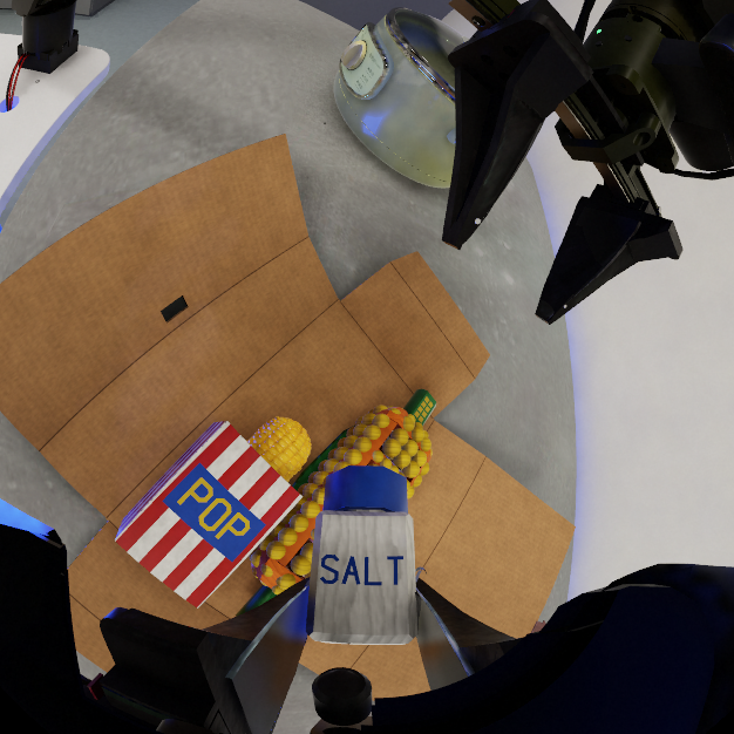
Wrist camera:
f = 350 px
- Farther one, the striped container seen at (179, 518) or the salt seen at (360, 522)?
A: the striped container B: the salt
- A
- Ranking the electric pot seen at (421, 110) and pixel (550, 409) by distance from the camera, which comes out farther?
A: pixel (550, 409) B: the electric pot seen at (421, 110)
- A
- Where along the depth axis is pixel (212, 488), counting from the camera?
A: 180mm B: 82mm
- A
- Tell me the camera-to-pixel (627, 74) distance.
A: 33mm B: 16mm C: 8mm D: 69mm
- D
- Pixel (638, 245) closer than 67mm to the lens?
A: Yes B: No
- B
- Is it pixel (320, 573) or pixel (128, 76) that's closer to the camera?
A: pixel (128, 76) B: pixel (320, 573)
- B
